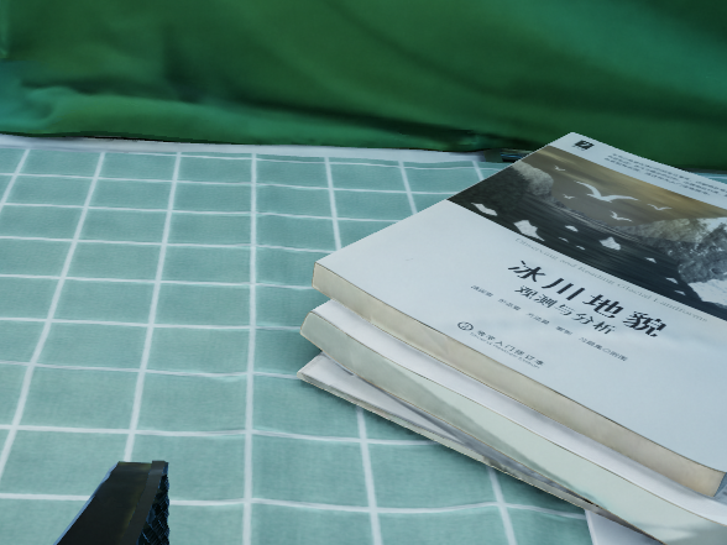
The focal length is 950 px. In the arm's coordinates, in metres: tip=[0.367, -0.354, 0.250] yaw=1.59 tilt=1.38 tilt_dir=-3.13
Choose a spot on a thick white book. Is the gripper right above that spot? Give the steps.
Thick white book: pixel (632, 494)
Spot straight below the gripper: below the image
Gap right in the image ≈ 0.106 m
Gap up in the image ≈ 0.157 m
Image right, in the arm's axes = (cos(yaw), sin(yaw)) = (cos(1.59), sin(1.59)) = (-0.019, 1.000)
Image up, in the arm's axes = (-sin(yaw), cos(yaw)) = (-1.000, -0.019)
Move = gap right · image right + gap up · image up = 0.106 · (-0.019, 1.000) + 0.157 · (-1.000, -0.019) = (-0.159, 0.103) m
New position = tip + move = (0.367, -0.354) + (-0.159, 0.103) = (0.208, -0.251) m
Distance to move = √((-0.159)² + 0.103²) = 0.189 m
Lined up (within 0.02 m)? 0.189 ≥ 0.02, so no
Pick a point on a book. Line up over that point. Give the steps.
Book: pixel (627, 325)
Spot straight below the gripper: below the image
Gap right in the image ≈ 0.131 m
Gap up in the image ≈ 0.246 m
Image right, in the arm's axes = (cos(yaw), sin(yaw)) = (cos(1.59), sin(1.59)) = (-0.019, 1.000)
Image up, in the arm's axes = (-sin(yaw), cos(yaw)) = (-1.000, -0.019)
Move = gap right · image right + gap up · image up = 0.131 · (-0.019, 1.000) + 0.246 · (-1.000, -0.019) = (-0.248, 0.126) m
New position = tip + move = (0.367, -0.354) + (-0.248, 0.126) = (0.119, -0.228) m
Distance to move = √((-0.248)² + 0.126²) = 0.278 m
Lined up already (within 0.02 m)? 0.278 ≥ 0.02, so no
